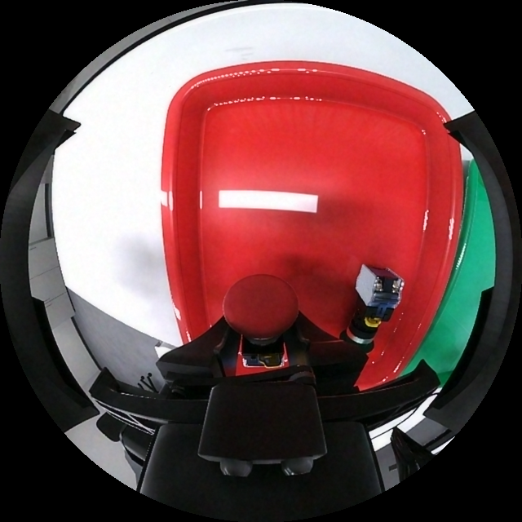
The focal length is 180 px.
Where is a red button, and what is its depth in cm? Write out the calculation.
Position in the image: (249, 300)
Endpoints: (226, 320), (295, 320)
Size in the image = 295 - 226 = 69 px
Physical size ≈ 3.1 cm
Distance = focal length · physical size / size in the image = 180 · 3.1 / 69 = 8.1 cm
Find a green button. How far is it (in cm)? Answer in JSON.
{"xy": [369, 311], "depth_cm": 11.7}
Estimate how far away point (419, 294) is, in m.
0.12
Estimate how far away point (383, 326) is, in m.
0.15
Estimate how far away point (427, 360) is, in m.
0.16
